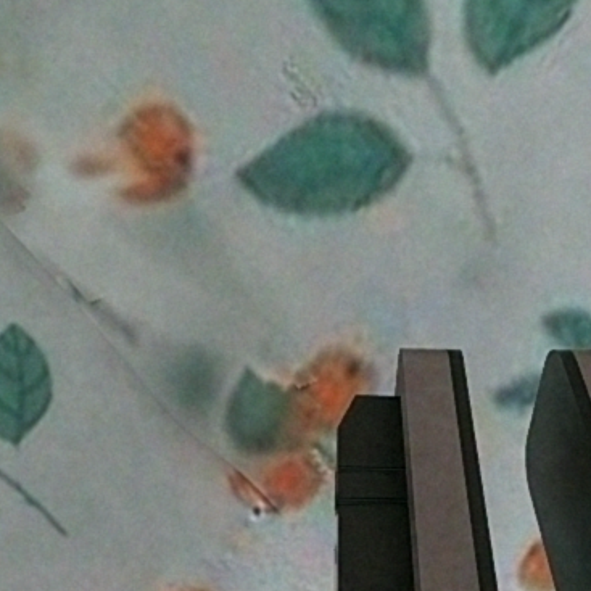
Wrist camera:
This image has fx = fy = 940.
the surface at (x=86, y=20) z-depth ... 23.8 cm.
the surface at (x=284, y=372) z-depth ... 25.3 cm.
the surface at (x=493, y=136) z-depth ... 24.3 cm.
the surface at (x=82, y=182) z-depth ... 24.4 cm.
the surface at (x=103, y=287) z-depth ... 24.9 cm.
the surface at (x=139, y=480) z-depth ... 25.7 cm.
